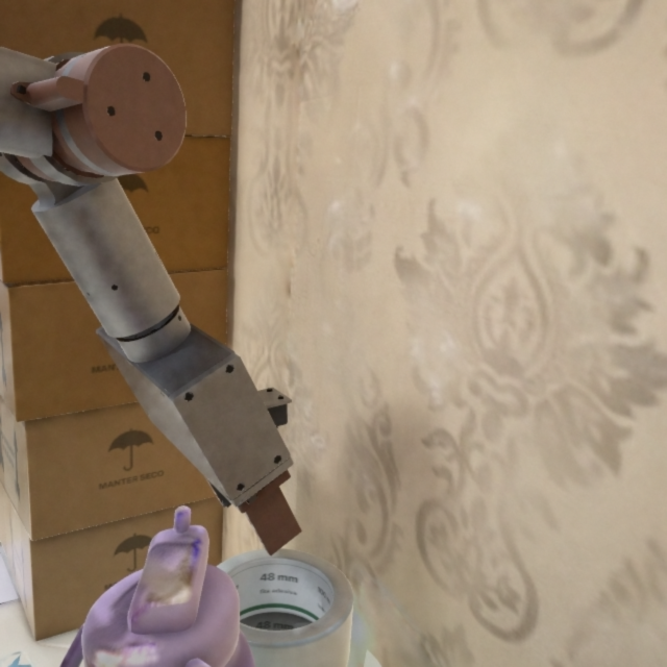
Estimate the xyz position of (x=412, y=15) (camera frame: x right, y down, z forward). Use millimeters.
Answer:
(46, -187, 451)

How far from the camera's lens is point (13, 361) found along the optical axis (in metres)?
0.621

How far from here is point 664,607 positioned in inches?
13.61

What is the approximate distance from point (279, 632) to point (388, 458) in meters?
0.131

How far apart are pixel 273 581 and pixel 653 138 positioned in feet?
1.304

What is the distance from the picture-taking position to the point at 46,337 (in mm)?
630

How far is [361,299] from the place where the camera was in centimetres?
53.0

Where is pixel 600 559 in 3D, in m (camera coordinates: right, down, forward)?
(0.130, 0.110, 0.374)

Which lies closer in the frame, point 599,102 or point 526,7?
point 599,102

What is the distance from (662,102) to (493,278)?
128 millimetres

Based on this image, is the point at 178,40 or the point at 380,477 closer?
the point at 380,477

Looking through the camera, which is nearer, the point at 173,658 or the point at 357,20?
the point at 173,658

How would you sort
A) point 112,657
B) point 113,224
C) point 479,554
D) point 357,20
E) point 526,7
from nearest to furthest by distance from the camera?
point 112,657
point 526,7
point 113,224
point 479,554
point 357,20

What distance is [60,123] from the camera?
1.110 feet

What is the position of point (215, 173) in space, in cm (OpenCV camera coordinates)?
(-10.3, -13.9, 66.9)

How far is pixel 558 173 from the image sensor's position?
0.371m

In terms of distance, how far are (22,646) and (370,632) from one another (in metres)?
0.361

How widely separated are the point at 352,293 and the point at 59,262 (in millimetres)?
250

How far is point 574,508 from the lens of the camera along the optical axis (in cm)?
38.5

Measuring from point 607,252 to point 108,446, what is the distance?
49.4cm

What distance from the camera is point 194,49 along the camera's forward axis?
626 mm

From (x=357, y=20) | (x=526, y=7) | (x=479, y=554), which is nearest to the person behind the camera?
(x=526, y=7)

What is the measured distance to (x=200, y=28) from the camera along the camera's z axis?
62.4 cm
